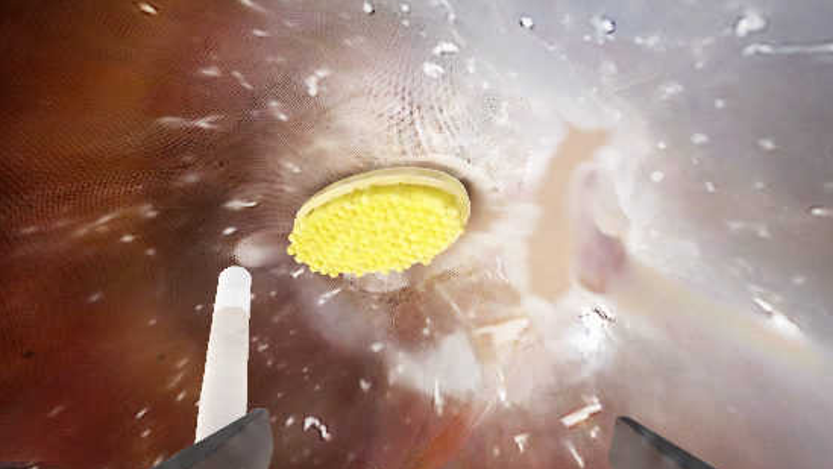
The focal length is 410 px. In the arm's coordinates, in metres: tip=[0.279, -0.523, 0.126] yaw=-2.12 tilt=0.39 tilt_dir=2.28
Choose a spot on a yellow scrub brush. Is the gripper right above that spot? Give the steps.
Yellow scrub brush: at (389, 201)
Where the gripper would land: (481, 130)
Offset right in the image ≈ -0.051 m
Offset up in the image ≈ -0.035 m
Image right, in the arm's axes = (cos(yaw), sin(yaw)) = (cos(-2.12), sin(-2.12)) = (-0.522, -0.853)
Image up, in the arm's axes = (-sin(yaw), cos(yaw)) = (0.853, -0.522)
Move = offset right * image right + offset up * image up = -0.051 * (-0.522, -0.853) + (-0.035) * (0.853, -0.522) = (-0.003, 0.062) m
Goal = tip + move = (0.279, -0.523) + (-0.003, 0.062) = (0.276, -0.461) m
Distance to move = sqrt((-0.003)^2 + 0.062^2) = 0.062 m
Lined up (within 0.02 m)? 0.062 >= 0.02, so no
